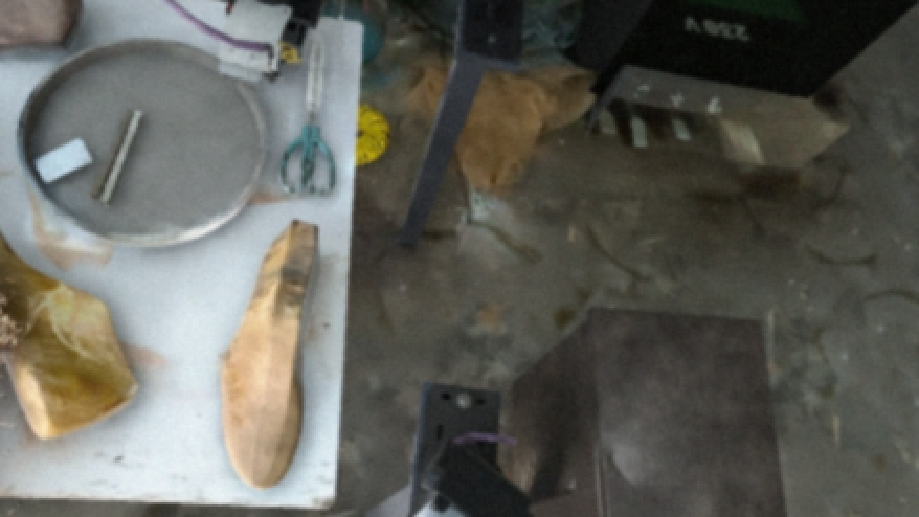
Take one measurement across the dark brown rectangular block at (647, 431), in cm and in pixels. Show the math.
True span ≈ 45.9 cm
Opposite edges: (513, 431), (776, 431)
Span in the image = 776 - 513 = 263 px
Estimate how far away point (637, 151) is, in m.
1.65
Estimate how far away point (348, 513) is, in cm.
123.9
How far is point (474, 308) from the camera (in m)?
1.43
